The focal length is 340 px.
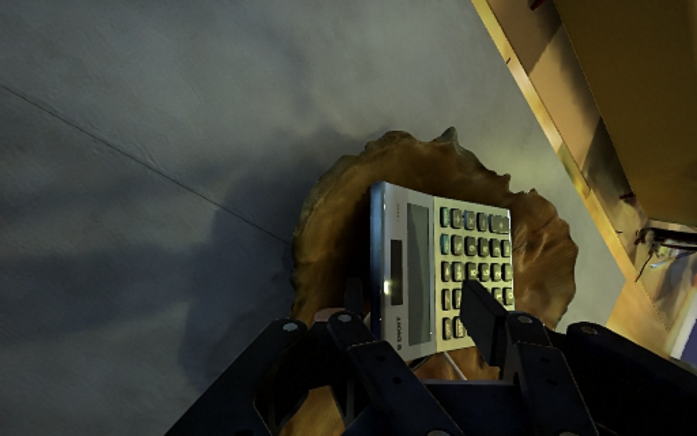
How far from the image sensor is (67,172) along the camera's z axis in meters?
0.144

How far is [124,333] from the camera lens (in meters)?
0.169

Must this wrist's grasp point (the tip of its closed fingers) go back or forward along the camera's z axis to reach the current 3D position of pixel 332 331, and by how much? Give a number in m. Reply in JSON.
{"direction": "back", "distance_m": 0.056}

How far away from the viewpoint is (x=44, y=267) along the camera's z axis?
5.78 inches

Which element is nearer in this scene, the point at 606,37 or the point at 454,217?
the point at 454,217

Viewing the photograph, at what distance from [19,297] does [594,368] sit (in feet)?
0.737

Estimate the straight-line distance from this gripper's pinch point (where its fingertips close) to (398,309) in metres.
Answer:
0.022

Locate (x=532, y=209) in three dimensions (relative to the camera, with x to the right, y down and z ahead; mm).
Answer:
(153, -7, 279)

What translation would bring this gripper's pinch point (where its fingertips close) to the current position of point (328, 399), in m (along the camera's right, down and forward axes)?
(-0.042, 0.072, 0.038)

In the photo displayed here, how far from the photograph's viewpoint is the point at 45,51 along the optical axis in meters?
0.133

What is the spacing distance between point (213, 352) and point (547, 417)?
0.179 meters

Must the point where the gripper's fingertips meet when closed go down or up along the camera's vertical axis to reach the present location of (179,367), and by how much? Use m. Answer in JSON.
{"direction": "down", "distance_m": 0.045}

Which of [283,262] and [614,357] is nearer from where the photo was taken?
[614,357]

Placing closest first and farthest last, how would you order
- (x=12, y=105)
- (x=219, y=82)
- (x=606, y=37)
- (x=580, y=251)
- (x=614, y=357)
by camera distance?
(x=614, y=357) → (x=12, y=105) → (x=219, y=82) → (x=580, y=251) → (x=606, y=37)

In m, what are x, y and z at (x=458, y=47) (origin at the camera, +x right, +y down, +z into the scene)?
(0.082, -0.128, 0.252)

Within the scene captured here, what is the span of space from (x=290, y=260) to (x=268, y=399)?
124mm

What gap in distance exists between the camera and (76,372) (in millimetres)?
162

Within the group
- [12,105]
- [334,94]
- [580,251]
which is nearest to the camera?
[12,105]

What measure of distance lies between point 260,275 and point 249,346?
107mm

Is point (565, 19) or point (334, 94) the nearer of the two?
point (334, 94)

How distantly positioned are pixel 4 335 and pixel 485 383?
192 millimetres

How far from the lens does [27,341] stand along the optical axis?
0.149 metres

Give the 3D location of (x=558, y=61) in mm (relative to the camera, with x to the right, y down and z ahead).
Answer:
(1026, -760, 1641)

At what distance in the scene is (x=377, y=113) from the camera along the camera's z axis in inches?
8.87

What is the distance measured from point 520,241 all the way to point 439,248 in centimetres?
12.2

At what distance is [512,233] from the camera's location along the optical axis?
0.283m

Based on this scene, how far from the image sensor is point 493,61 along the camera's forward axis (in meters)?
0.277
